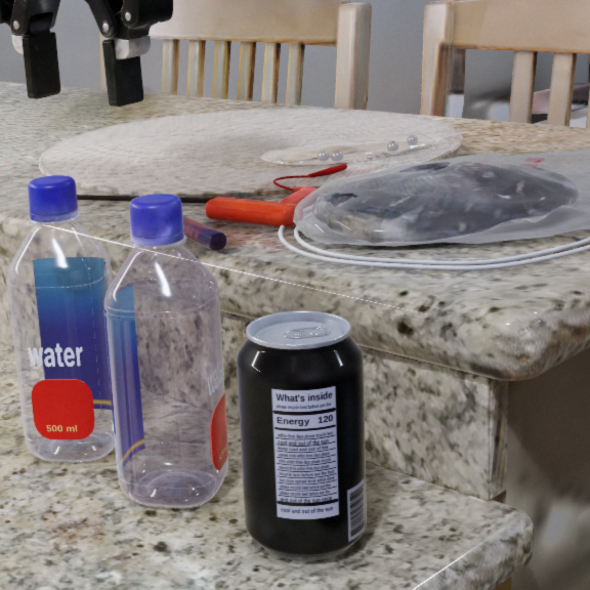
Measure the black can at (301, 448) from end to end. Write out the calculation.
Physical size ~ 13.3 cm
Edge pixels: (298, 311), (304, 561)
Apparent size = sqrt((304 - 298)**2 + (561 - 311)**2) = 250 px
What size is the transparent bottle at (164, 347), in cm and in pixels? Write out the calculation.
Physical size ~ 15.4 cm
Edge pixels: (158, 245), (174, 507)
Apparent size = sqrt((174 - 158)**2 + (507 - 245)**2) = 262 px
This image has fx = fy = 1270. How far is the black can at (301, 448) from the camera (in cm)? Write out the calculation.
Distance = focal length * physical size / apparent size = 1270 * 13.3 / 250 = 67.6 cm
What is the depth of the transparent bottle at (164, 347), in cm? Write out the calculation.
Distance = focal length * physical size / apparent size = 1270 * 15.4 / 262 = 74.6 cm
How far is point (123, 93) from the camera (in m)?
0.71
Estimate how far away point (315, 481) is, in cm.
65.4
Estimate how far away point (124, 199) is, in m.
1.00
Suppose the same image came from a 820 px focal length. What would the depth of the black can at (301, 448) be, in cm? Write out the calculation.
Distance = focal length * physical size / apparent size = 820 * 13.3 / 250 = 43.6 cm
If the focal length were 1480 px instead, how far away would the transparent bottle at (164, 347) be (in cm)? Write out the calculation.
Distance = focal length * physical size / apparent size = 1480 * 15.4 / 262 = 87.0 cm
